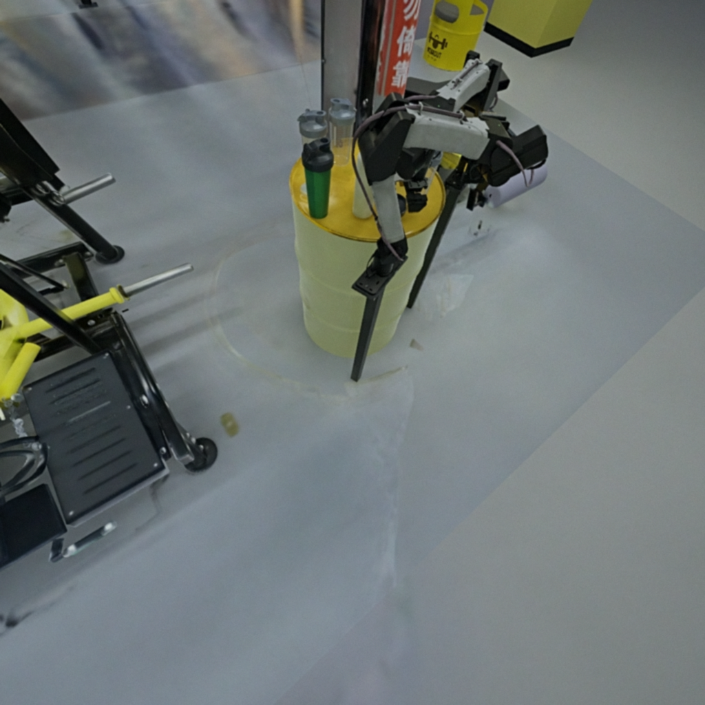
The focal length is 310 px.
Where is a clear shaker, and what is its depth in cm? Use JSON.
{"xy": [343, 140], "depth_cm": 112.5}
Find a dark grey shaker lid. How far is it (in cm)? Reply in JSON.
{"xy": [321, 151], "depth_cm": 90.1}
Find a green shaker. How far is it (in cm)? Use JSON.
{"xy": [313, 182], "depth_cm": 94.9}
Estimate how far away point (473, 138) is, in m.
0.62
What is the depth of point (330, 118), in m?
1.07
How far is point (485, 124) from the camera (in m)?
0.63
